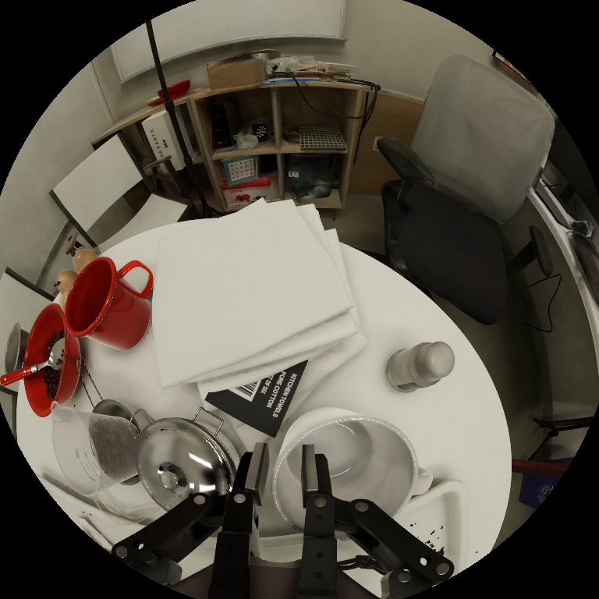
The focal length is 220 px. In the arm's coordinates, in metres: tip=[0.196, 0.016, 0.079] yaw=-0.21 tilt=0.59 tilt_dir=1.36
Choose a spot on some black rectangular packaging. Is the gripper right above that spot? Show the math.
Black rectangular packaging: pixel (266, 406)
Going straight down, the gripper lands at: (289, 434)
Error right in the picture: about -0.017 m
Error up in the picture: about 0.028 m
Picture right, in the arm's axes = (cos(yaw), sin(yaw)) = (cos(-0.21), sin(-0.21)) = (0.978, -0.208)
Picture up, in the arm's axes = (-sin(yaw), cos(yaw)) = (0.208, 0.978)
Move = error right * picture right + error up * picture up = -0.017 * (0.978, -0.208) + 0.028 * (0.208, 0.978) = (-0.011, 0.031) m
Target = tip + move = (0.196, 0.016) + (-0.011, 0.031) = (0.185, 0.047) m
Distance to move = sqrt((-0.011)^2 + 0.031^2) = 0.033 m
Lined up (within 0.02 m)? 0.033 >= 0.02, so no
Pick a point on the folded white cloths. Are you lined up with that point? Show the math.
Folded white cloths: pixel (239, 281)
Going straight down, the gripper lands at: (289, 434)
Error right in the picture: about -0.036 m
Error up in the picture: about 0.116 m
Picture right, in the arm's axes = (cos(yaw), sin(yaw)) = (cos(-0.21), sin(-0.21)) = (0.978, -0.208)
Picture up, in the arm's axes = (-sin(yaw), cos(yaw)) = (0.208, 0.978)
Move = error right * picture right + error up * picture up = -0.036 * (0.978, -0.208) + 0.116 * (0.208, 0.978) = (-0.011, 0.121) m
Target = tip + move = (0.196, 0.016) + (-0.011, 0.121) = (0.185, 0.137) m
Distance to move = sqrt((-0.011)^2 + 0.121^2) = 0.121 m
Lined up (within 0.02 m)? 0.121 >= 0.02, so no
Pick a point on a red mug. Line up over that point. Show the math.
Red mug: pixel (96, 288)
Going straight down, the gripper lands at: (289, 434)
Error right in the picture: about -0.242 m
Error up in the picture: about 0.128 m
Picture right, in the arm's axes = (cos(yaw), sin(yaw)) = (cos(-0.21), sin(-0.21)) = (0.978, -0.208)
Picture up, in the arm's axes = (-sin(yaw), cos(yaw)) = (0.208, 0.978)
Move = error right * picture right + error up * picture up = -0.242 * (0.978, -0.208) + 0.128 * (0.208, 0.978) = (-0.210, 0.176) m
Target = tip + move = (0.196, 0.016) + (-0.210, 0.176) = (-0.014, 0.192) m
Distance to move = sqrt((-0.210)^2 + 0.176^2) = 0.274 m
Lined up before the move (within 0.02 m)? 0.274 >= 0.02, so no
